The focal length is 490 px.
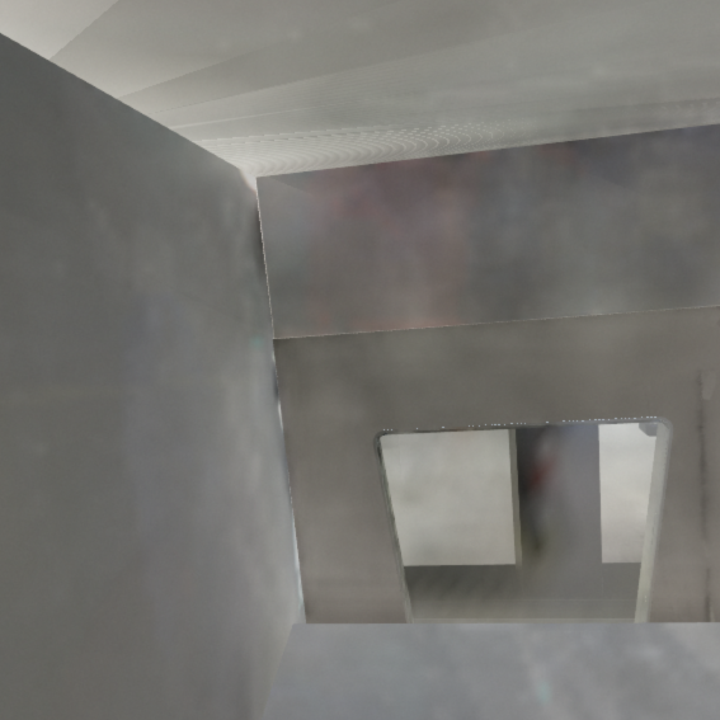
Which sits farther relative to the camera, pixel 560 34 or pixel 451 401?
pixel 451 401

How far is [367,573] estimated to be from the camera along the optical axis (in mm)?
275

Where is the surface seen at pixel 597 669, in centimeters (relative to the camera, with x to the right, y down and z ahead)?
(10.1, 13.1, 21.1)

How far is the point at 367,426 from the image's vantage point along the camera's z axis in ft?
0.847

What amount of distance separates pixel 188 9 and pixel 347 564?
0.851 feet

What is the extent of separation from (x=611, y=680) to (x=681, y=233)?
19.7 centimetres

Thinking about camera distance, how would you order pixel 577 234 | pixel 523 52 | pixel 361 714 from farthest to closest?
1. pixel 577 234
2. pixel 361 714
3. pixel 523 52

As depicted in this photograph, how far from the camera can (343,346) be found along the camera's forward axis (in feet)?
0.824

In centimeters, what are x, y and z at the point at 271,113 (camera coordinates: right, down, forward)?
(-2.7, -7.6, 14.8)

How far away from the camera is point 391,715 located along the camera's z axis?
0.649 ft

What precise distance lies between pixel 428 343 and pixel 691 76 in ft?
0.466

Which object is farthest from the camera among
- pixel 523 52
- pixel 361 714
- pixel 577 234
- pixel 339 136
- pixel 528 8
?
pixel 577 234

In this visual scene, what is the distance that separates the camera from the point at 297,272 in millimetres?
245

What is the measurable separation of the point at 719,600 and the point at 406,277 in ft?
0.763

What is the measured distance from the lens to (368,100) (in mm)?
144

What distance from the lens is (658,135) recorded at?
217mm

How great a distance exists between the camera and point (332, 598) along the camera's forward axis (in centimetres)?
28.0

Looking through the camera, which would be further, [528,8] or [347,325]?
[347,325]

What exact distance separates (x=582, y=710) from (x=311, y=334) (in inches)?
7.68

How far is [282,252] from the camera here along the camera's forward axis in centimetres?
24.3

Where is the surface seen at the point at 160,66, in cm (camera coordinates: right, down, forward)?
(-4.5, -6.7, 10.9)

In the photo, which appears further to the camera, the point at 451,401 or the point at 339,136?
the point at 451,401
